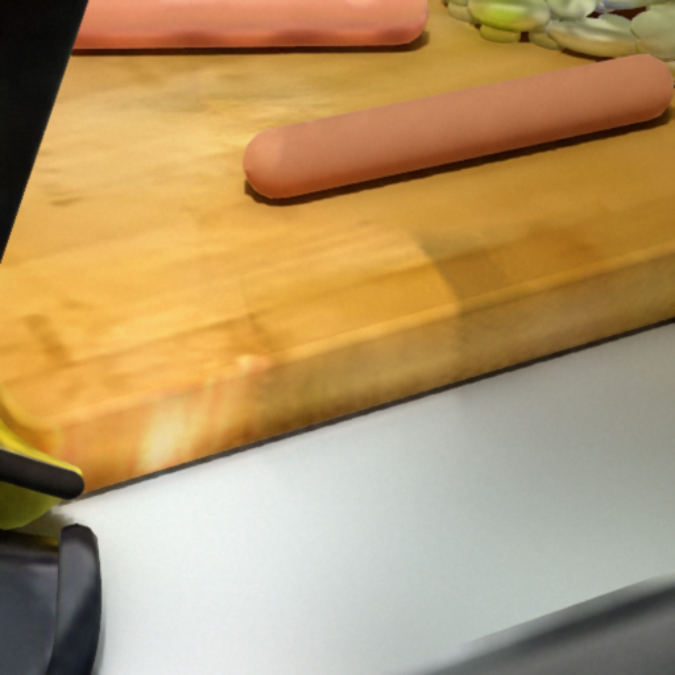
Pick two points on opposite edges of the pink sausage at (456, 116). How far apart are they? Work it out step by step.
Physical span ≈ 1.8 cm
Endpoints: (451, 92), (465, 159)
Span in the image = √((465 - 451)² + (159 - 92)²) = 68 px
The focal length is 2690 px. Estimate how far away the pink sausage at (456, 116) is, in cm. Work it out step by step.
Distance from the camera = focal length · physical span / span in the image = 2690 · 1.8 / 68 = 71.2 cm
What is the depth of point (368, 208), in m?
0.702
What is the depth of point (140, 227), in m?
0.689
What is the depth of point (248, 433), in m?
0.654
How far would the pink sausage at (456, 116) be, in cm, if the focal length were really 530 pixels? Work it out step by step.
Distance from the camera = focal length · physical span / span in the image = 530 · 1.8 / 68 = 14.0 cm
